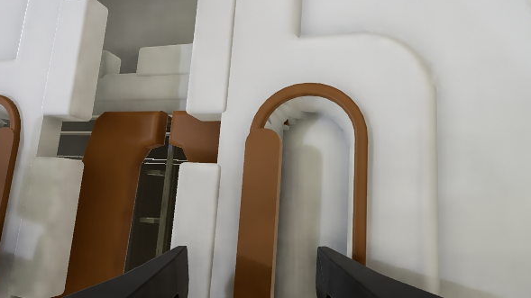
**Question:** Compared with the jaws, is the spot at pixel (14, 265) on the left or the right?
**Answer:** Left

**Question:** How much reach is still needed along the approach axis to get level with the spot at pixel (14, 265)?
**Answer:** 0.033 metres

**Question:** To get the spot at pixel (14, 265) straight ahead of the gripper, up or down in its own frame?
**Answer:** Down

